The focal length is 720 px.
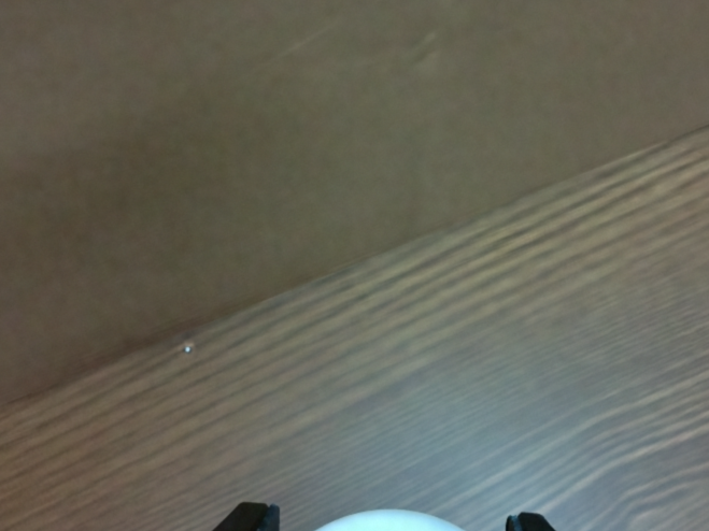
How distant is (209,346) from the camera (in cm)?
34.2

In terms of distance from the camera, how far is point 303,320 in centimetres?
34.9

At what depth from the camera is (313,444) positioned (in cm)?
31.2

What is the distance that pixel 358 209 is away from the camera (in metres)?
0.335

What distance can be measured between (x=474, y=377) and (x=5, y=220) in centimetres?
20.1

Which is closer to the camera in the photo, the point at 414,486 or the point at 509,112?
the point at 414,486

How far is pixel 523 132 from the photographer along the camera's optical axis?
0.347m

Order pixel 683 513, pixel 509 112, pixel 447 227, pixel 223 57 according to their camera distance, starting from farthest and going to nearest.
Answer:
pixel 447 227, pixel 509 112, pixel 683 513, pixel 223 57

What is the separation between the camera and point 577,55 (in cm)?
32.1

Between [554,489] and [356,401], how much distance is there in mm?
93

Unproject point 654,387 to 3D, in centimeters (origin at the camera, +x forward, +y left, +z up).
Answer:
(32.2, -13.8, -5.6)

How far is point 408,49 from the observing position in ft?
0.904

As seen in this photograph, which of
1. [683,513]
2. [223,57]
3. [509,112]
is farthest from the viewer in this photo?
[509,112]

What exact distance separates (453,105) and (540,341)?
119 millimetres

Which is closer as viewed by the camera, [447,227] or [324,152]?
[324,152]

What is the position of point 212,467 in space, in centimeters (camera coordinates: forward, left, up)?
(30.8, 6.0, -8.5)

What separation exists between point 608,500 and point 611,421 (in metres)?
0.036

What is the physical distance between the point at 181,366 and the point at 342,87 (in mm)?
150

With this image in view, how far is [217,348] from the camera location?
0.342 metres

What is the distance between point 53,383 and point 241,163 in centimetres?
13.9

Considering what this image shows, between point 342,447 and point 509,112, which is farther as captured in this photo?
point 509,112

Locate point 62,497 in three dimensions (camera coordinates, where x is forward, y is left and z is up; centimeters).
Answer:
(30.3, 11.9, -9.5)

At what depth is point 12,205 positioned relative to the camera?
9.91 inches
